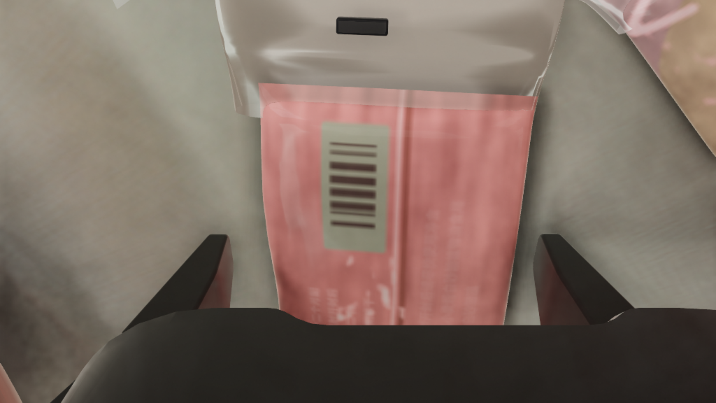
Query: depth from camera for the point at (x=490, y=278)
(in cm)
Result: That's 15 centimeters.
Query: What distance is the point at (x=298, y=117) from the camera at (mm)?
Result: The point at (x=298, y=117) sits about 139 millimeters away.
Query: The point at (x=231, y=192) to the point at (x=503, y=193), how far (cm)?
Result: ~6 centimeters
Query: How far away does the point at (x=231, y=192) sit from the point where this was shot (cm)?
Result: Estimated at 16 centimeters.
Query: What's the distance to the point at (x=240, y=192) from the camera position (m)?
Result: 0.16 meters or so.
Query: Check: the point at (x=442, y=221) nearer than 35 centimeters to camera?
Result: Yes.
